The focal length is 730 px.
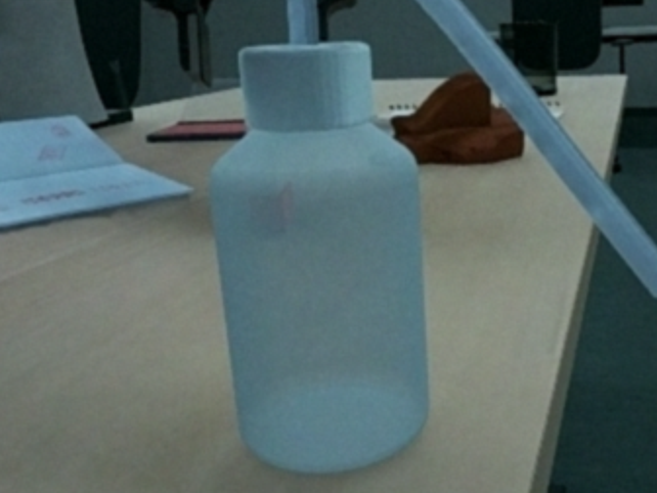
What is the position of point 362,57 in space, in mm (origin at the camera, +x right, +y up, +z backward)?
(9, 46, -174)

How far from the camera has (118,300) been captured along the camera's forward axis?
1.089 feet

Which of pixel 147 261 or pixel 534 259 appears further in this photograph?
pixel 147 261

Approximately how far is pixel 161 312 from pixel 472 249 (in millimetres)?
148

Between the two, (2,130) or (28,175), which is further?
(2,130)

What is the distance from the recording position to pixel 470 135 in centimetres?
55.5

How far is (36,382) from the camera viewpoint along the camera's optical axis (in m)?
0.262

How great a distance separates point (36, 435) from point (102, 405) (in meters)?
0.020

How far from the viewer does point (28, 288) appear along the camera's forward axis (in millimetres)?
358

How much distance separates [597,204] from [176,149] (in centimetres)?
61.5

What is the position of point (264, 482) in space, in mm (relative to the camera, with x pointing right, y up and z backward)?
(-15, -60, -192)

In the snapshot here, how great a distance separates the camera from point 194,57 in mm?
418

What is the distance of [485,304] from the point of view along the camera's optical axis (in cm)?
28.8

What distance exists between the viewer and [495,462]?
0.187 metres

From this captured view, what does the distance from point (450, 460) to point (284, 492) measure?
4.3cm

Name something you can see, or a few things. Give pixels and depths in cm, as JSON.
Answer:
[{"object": "white squeeze bottle", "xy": [341, 286], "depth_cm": 17.3}]

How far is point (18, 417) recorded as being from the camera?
240 mm

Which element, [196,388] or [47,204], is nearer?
[196,388]
